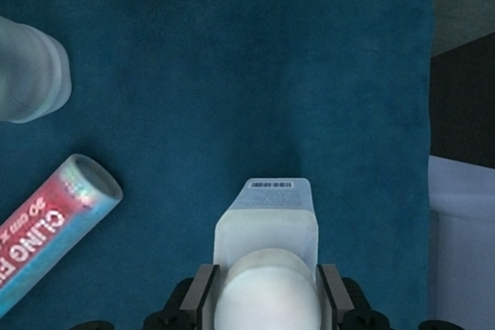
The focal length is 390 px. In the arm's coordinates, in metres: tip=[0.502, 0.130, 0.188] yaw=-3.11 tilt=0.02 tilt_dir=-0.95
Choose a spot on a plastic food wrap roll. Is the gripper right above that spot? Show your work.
Plastic food wrap roll: at (25, 237)
Spot straight below the gripper: (271, 216)
Offset right in the image ≈ -0.157 m
Offset up in the image ≈ -0.010 m
Image right, in the arm's axes = (cos(yaw), sin(yaw)) = (cos(-3.11), sin(-3.11)) = (-1.000, -0.032)
Image up, in the arm's axes = (-sin(yaw), cos(yaw)) = (0.032, -1.000)
Move = offset right × image right + offset up × image up = -0.157 × (-1.000, -0.032) + (-0.010) × (0.032, -1.000) = (0.157, 0.015) m
Target = tip + move = (0.502, 0.130) + (0.157, 0.015) = (0.659, 0.145) m
Length of the move = √(0.157² + 0.015²) = 0.158 m
Lined up (within 0.02 m)? 0.158 ≥ 0.02, so no
